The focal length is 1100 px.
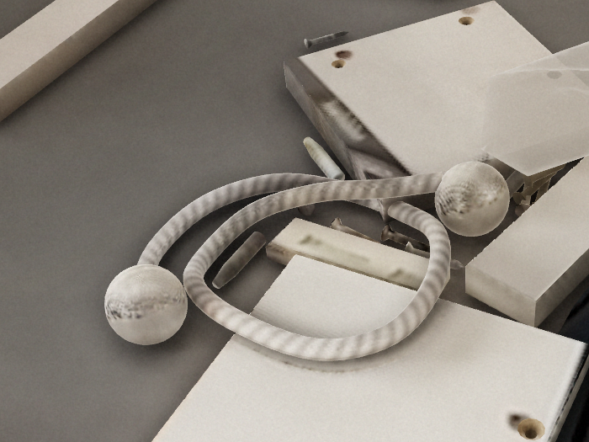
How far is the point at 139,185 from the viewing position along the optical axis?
455 mm

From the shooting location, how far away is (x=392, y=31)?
498 millimetres

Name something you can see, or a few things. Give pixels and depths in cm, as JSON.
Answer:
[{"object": "grey looped cord", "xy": [459, 202], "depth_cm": 39.3}, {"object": "wall plug", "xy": [331, 167], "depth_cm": 44.2}, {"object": "white slat", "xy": [519, 266], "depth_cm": 37.8}]

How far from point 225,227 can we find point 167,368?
63 mm

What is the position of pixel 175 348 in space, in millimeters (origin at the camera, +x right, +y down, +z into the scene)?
(-41, 44, 385)

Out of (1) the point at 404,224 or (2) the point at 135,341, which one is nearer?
(2) the point at 135,341

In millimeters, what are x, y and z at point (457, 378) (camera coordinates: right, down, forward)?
(51, 49, 343)

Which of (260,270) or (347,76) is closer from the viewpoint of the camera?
(260,270)

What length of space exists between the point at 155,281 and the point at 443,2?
242mm

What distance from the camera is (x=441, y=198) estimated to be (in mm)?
399

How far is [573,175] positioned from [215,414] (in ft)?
0.54

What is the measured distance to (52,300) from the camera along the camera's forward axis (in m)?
0.41

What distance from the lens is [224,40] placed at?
0.53 m

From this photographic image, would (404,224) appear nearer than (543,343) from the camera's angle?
No

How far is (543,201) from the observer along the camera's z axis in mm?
402

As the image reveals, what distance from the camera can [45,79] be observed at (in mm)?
513

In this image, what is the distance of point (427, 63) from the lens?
0.48 m

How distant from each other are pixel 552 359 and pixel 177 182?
17.9 centimetres
